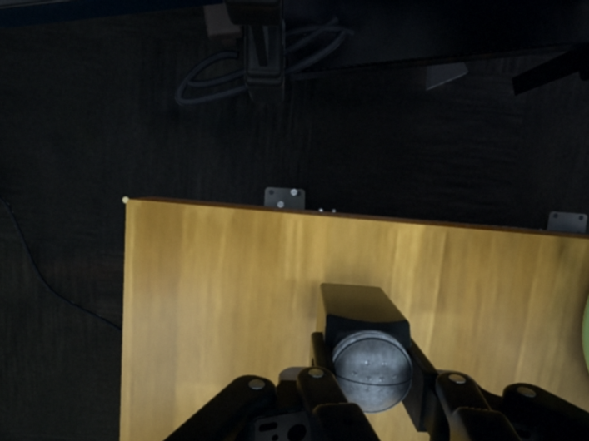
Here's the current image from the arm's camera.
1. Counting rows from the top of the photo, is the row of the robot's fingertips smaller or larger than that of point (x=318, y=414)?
The row number is smaller for the robot's fingertips.
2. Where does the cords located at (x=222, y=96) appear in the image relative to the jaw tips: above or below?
The cords located at (x=222, y=96) appears above the jaw tips in the image.
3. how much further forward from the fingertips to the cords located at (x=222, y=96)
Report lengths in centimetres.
Around 12.2 centimetres forward.
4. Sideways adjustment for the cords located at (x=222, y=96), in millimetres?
For the cords located at (x=222, y=96): 76 millimetres to the left.
